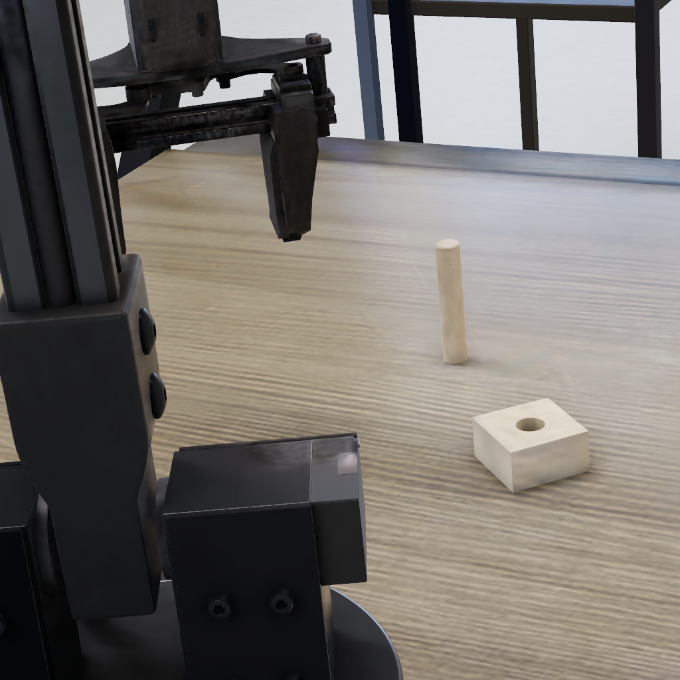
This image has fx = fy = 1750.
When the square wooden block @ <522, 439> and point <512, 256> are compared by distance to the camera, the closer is the square wooden block @ <522, 439>.
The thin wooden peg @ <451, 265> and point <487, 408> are 5.7 centimetres apart.
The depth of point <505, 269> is 74.8 centimetres.
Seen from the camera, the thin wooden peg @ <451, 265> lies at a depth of 65.1 centimetres.
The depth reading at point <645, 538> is 54.3 centimetres.
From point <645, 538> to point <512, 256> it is 24.0 centimetres.
